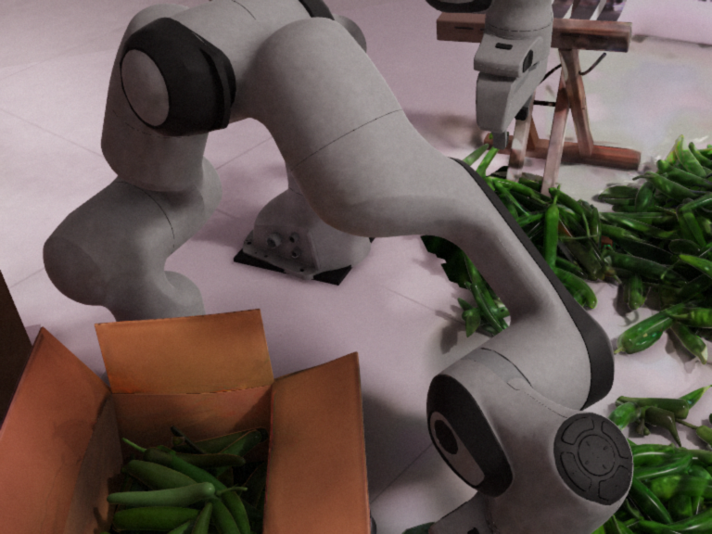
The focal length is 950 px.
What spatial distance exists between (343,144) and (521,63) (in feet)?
1.654

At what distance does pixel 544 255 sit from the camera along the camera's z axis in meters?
1.489

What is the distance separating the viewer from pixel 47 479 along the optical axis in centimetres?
81.8

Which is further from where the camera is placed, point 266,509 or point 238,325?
point 238,325

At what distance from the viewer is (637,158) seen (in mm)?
1749

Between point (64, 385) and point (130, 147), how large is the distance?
0.252 metres

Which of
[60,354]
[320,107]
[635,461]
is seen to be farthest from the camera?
[635,461]

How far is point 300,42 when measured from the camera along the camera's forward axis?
2.520ft

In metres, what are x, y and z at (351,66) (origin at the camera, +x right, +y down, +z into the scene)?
(-0.003, -0.164, 0.772)

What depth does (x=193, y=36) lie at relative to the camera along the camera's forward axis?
0.795 metres

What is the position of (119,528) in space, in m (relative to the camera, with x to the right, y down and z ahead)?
(-0.218, 0.241, 0.870)

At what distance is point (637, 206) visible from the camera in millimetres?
1593

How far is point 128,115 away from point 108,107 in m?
0.038

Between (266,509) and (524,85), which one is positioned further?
(524,85)

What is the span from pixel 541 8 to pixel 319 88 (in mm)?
544

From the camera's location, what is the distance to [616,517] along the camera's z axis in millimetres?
1116

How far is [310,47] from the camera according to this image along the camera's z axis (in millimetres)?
767
